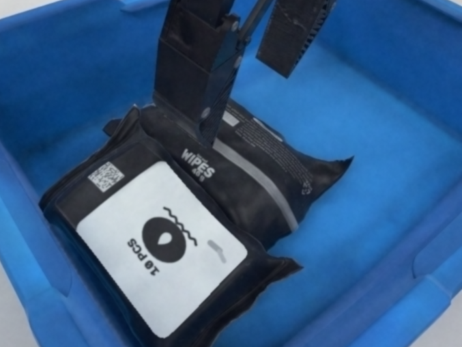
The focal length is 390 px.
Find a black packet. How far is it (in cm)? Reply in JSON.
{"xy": [168, 276], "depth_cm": 17.2}
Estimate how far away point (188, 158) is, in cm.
22.3
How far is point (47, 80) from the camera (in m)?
0.239
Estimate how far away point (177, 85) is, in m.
0.160
